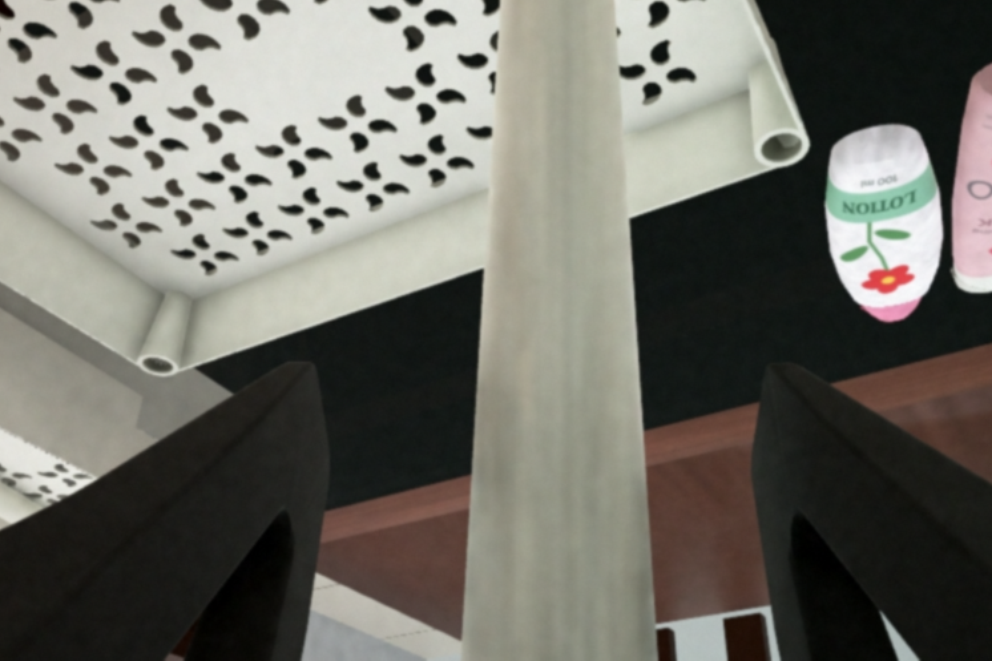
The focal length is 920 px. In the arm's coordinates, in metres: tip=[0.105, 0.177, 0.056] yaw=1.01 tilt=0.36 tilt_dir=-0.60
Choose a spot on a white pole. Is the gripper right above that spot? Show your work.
White pole: pixel (555, 53)
Spot straight below the gripper: (544, 94)
Offset right in the image ≈ 0.001 m
Offset up in the image ≈ 0.010 m
Image right, in the arm's axes = (cos(yaw), sin(yaw)) = (cos(1.01), sin(1.01)) = (0.532, 0.847)
Image up, in the arm's axes = (-sin(yaw), cos(yaw)) = (-0.847, 0.532)
Move = offset right × image right + offset up × image up = 0.001 × (0.532, 0.847) + 0.010 × (-0.847, 0.532) = (-0.008, 0.006) m
Goal = tip + move = (0.105, 0.177) + (-0.008, 0.006) = (0.097, 0.183) m
Distance to move = √((-0.008)² + 0.006²) = 0.010 m
Lined up (within 0.02 m)? 0.010 < 0.02, so yes
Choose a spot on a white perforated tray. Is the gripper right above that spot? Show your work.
White perforated tray: pixel (44, 258)
Spot straight below the gripper: (544, 94)
Offset right in the image ≈ -0.223 m
Offset up in the image ≈ -0.237 m
Image right, in the arm's axes = (cos(yaw), sin(yaw)) = (cos(1.01), sin(1.01)) = (0.532, 0.847)
Image up, in the arm's axes = (-sin(yaw), cos(yaw)) = (-0.847, 0.532)
Move = offset right × image right + offset up × image up = -0.223 × (0.532, 0.847) + (-0.237) × (-0.847, 0.532) = (0.082, -0.315) m
Goal = tip + move = (0.105, 0.177) + (0.082, -0.315) = (0.187, -0.138) m
Distance to move = √(0.082² + (-0.315)²) = 0.325 m
Lined up (within 0.02 m)? 0.325 ≥ 0.02, so no
